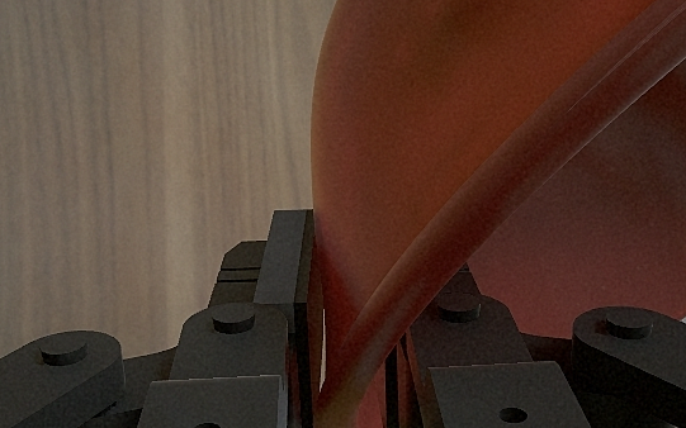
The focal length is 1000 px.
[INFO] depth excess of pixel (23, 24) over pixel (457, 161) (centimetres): 20
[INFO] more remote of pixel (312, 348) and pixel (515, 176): pixel (312, 348)
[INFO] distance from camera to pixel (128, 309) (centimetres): 31
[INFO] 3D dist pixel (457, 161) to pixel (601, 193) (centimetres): 13
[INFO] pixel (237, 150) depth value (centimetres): 37
